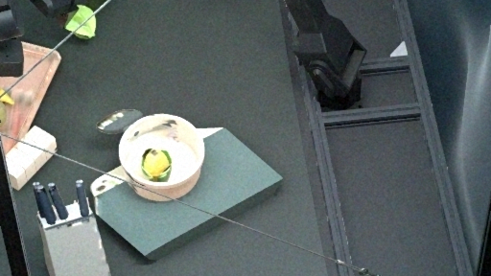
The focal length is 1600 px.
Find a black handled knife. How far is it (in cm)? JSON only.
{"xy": [84, 210], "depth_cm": 218.2}
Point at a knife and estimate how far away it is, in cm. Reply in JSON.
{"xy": [47, 211], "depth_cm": 217.4}
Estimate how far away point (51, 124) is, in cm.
244.8
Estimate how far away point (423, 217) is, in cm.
234.6
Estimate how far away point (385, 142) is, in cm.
242.5
